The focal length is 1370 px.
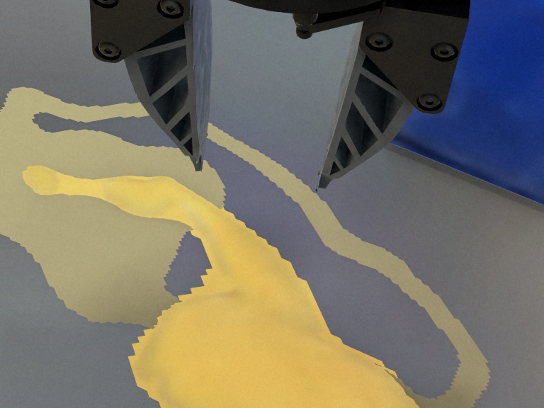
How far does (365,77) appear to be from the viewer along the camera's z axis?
33.9 centimetres

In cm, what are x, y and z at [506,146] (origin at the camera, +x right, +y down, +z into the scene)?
(8.6, -2.1, 49.8)

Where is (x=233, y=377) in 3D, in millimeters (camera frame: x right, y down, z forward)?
(-12, 54, 424)

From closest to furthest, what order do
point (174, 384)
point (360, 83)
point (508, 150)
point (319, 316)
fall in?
point (360, 83) < point (174, 384) < point (319, 316) < point (508, 150)

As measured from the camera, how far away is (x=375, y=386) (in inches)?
16.92

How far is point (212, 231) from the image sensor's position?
480 mm

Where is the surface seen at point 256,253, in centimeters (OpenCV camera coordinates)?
(-0.5, 1.7, 47.1)

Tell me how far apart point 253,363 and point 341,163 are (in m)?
0.093

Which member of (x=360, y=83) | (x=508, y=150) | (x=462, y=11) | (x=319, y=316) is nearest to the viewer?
(x=462, y=11)

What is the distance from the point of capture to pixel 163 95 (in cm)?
35.4

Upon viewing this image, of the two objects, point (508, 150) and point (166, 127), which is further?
point (508, 150)

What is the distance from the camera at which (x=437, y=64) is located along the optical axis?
0.309 metres

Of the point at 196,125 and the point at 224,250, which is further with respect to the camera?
the point at 224,250

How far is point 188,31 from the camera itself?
1.055ft

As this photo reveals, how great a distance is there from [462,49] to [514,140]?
40 mm

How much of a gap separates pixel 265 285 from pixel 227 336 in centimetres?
2.9

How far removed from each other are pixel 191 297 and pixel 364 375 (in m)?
0.066

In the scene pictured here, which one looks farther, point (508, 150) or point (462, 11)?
point (508, 150)

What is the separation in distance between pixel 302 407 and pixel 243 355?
0.026m

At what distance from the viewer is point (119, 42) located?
318mm

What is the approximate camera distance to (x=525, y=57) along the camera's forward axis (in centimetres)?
47.1

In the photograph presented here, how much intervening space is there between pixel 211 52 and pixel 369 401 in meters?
0.128

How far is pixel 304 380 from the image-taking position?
422 mm
